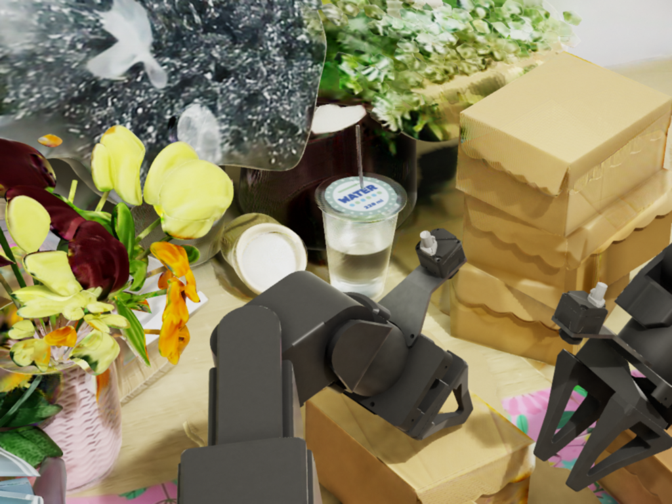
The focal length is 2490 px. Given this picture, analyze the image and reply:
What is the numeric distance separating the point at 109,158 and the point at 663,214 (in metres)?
0.493

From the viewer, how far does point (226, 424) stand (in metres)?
1.620

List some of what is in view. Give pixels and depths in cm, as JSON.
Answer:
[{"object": "orange flower", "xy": [171, 342], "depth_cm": 180.7}, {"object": "pale yellow flower", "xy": [90, 350], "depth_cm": 179.9}, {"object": "yellow tulip flower", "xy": [177, 193], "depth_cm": 182.4}, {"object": "clear water cup", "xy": [352, 216], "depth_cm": 207.3}, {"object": "brown box", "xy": [583, 121], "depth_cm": 198.6}]

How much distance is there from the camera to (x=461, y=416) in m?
1.856

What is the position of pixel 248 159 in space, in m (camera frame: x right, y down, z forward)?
(-0.071, -0.076, 2.025)

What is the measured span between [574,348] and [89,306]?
47.1cm

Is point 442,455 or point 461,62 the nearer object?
point 442,455

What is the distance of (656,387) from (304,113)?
47.2cm

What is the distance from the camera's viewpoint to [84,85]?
1.976m

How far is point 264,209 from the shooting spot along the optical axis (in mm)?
2202

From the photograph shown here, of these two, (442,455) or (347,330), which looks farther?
(442,455)

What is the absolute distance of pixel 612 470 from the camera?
177.0 cm

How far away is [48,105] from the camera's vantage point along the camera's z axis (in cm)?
196.9

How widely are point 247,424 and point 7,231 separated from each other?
0.522 meters

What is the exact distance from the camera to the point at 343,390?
177.2cm

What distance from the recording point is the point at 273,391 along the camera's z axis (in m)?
1.638

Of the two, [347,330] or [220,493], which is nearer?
[220,493]

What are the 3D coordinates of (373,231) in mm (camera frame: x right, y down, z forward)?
(32, -17, 2087)
